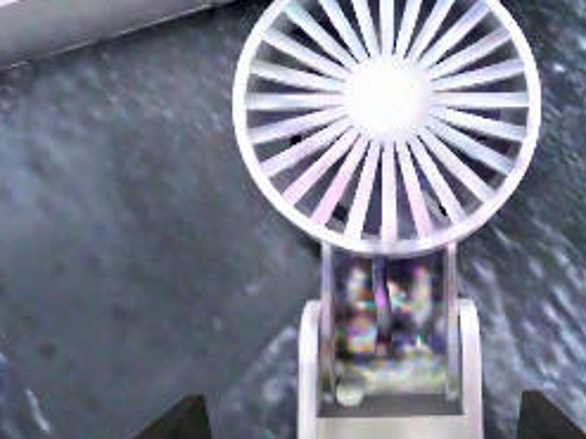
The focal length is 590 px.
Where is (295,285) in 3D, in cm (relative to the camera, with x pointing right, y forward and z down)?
(0.3, 15.5, 1.7)

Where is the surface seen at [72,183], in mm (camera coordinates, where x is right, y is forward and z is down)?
(-55, 171, -9)

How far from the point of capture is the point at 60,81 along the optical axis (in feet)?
0.582

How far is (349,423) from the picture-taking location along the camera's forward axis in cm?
11.7

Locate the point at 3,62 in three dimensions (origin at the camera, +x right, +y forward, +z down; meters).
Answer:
(-0.074, 0.177, -0.042)

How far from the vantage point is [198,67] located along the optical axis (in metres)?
0.172

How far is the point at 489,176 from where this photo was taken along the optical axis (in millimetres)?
131

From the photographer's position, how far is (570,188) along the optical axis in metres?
0.147

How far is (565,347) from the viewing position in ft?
0.458

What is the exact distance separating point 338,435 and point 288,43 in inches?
3.24

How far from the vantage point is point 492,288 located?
0.146 m

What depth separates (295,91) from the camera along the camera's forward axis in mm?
146

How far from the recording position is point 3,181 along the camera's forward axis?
174 mm

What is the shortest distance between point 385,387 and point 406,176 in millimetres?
48
